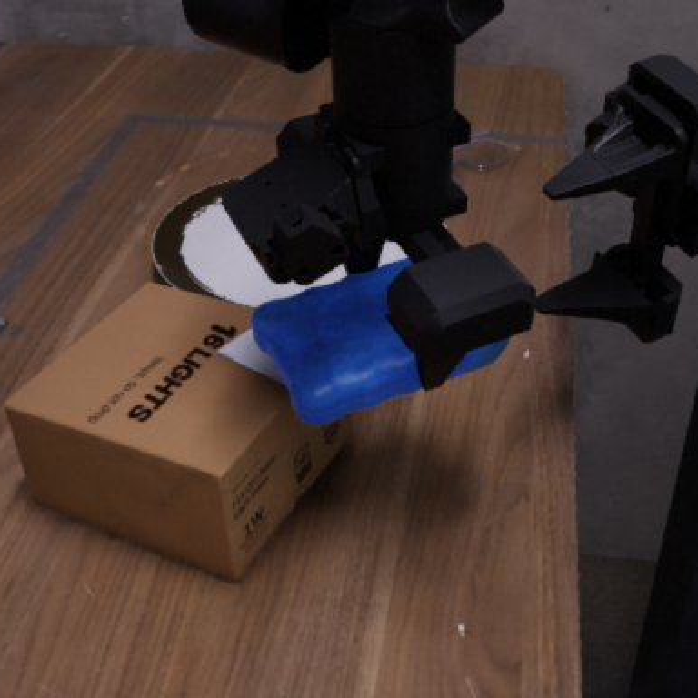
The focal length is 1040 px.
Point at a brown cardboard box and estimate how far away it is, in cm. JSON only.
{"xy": [169, 471], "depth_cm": 57.9}
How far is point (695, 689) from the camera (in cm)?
108.8
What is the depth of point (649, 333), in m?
0.684
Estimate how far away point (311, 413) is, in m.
0.542
